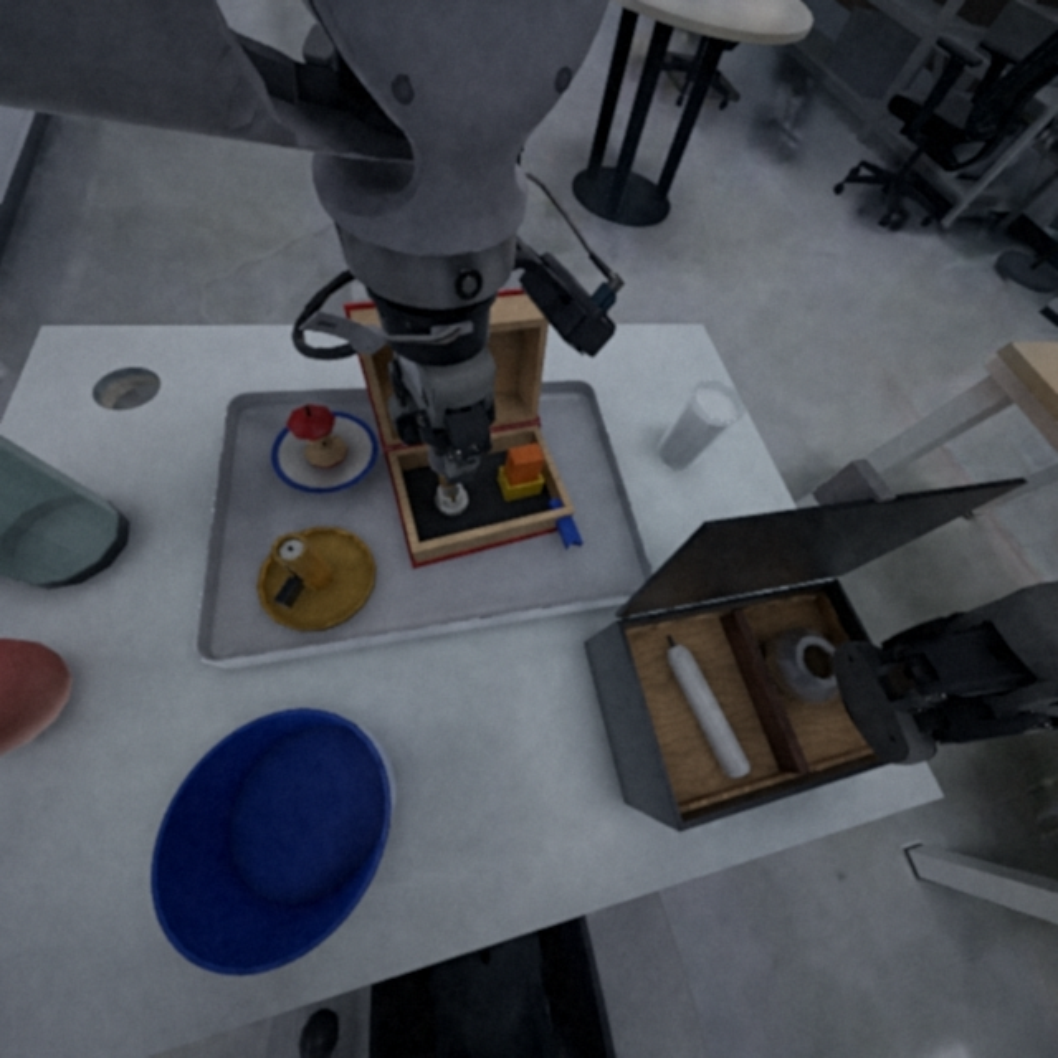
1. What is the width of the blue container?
Something like 12.5 cm.
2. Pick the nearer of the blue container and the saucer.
The blue container is closest.
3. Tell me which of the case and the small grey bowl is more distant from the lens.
The small grey bowl is more distant.
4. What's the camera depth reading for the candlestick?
It's roughly 31.1 cm from the lens.
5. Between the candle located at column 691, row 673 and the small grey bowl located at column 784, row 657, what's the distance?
Roughly 7.8 cm in a straight line.
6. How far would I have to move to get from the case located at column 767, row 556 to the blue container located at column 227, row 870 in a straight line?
About 39.3 cm, straight-line.
